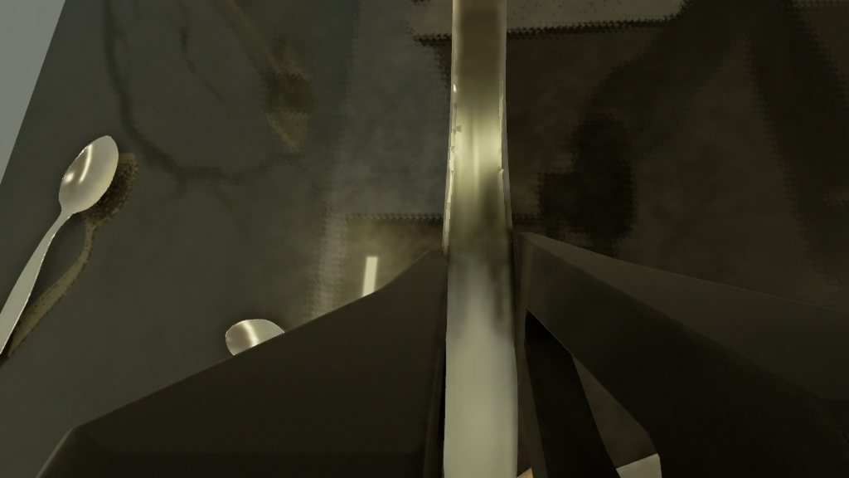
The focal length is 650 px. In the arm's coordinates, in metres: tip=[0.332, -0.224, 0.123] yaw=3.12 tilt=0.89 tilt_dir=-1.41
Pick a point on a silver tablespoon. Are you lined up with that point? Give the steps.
Silver tablespoon: pixel (89, 177)
Going straight down, the gripper lands at: (542, 419)
Offset right in the image ≈ -0.268 m
Offset up in the image ≈ 0.153 m
Image right, in the arm's axes = (cos(yaw), sin(yaw)) = (cos(3.12), sin(3.12)) = (-1.000, 0.022)
Image up, in the arm's axes = (-sin(yaw), cos(yaw)) = (-0.022, -1.000)
Move = offset right × image right + offset up × image up = -0.268 × (-1.000, 0.022) + 0.153 × (-0.022, -1.000) = (0.265, -0.159) m
Target = tip + move = (0.332, -0.224) + (0.265, -0.159) = (0.597, -0.383) m
Length of the move = √(0.265² + (-0.159)²) = 0.309 m
Lined up (within 0.02 m)? 0.309 ≥ 0.02, so no
